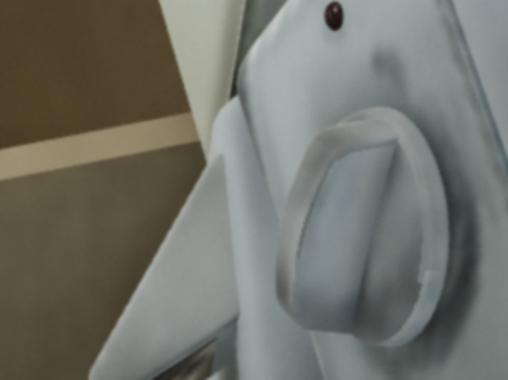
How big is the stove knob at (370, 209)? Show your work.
Physical span ≈ 5.5 cm
Opposite edges: (344, 333), (393, 109)
Span in pixels = √((393 − 344)² + (333 − 109)²) = 229 px
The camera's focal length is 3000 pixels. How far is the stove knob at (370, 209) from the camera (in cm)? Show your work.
Distance = focal length × physical span ÷ span in pixels = 3000 × 5.5 ÷ 229 = 72.1 cm
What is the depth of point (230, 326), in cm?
76.7
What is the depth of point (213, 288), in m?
0.77
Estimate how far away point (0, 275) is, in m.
0.96
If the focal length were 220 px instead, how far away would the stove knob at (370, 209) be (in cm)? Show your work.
Distance = focal length × physical span ÷ span in pixels = 220 × 5.5 ÷ 229 = 5.3 cm
